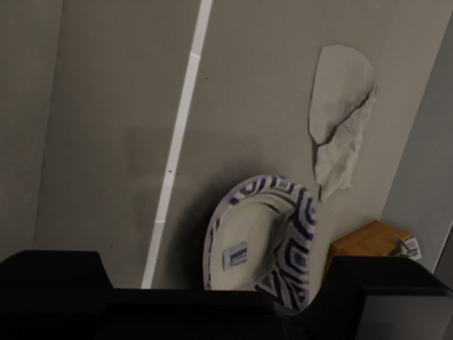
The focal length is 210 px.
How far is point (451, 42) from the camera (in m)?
0.406
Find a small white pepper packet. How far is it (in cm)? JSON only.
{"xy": [231, 254], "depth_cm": 20.5}
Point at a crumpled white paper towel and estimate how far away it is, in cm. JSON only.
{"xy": [334, 78], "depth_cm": 23.1}
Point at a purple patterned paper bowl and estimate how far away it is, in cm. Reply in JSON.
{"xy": [284, 253], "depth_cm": 23.0}
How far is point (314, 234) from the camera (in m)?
0.212
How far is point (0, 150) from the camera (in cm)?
10.0
